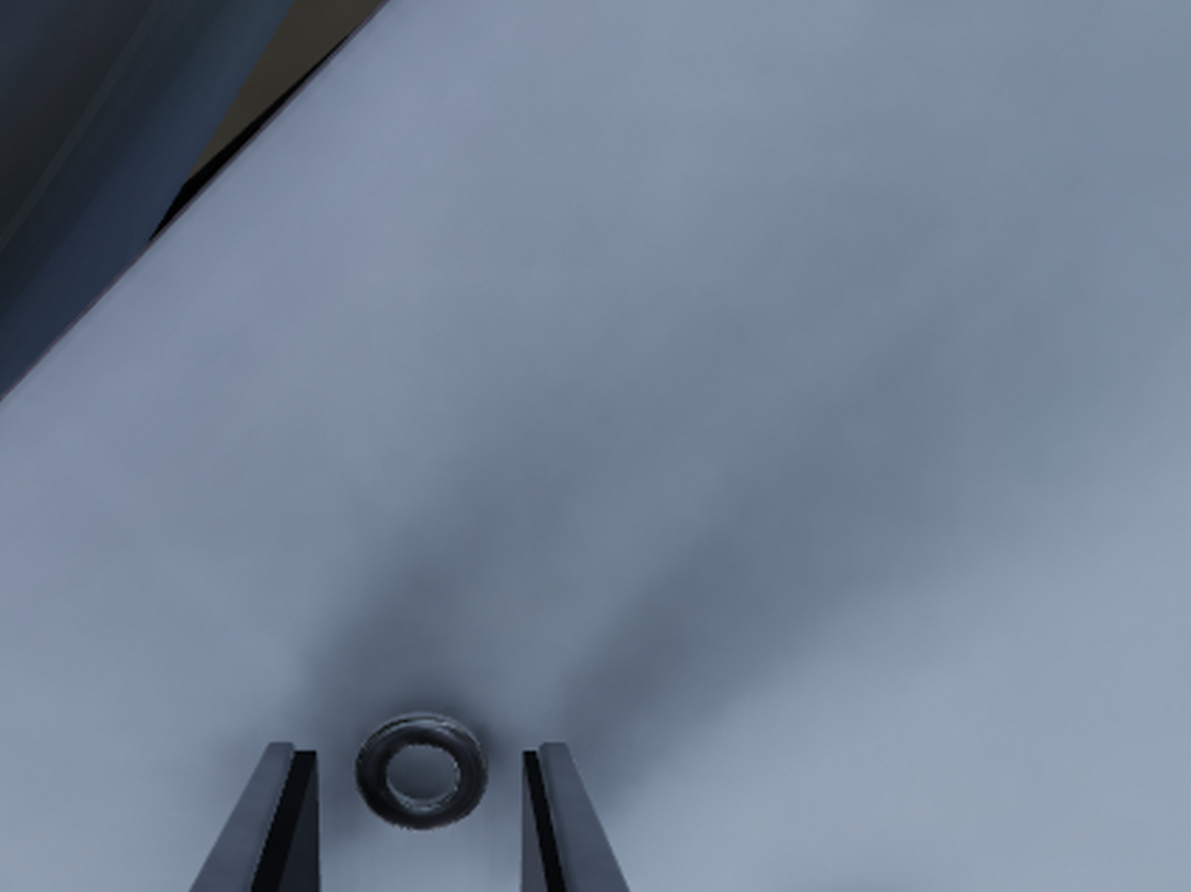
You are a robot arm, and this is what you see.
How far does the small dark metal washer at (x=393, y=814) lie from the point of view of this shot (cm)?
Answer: That's 17.5cm.
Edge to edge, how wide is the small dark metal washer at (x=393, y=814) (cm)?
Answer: 1.9cm or so.
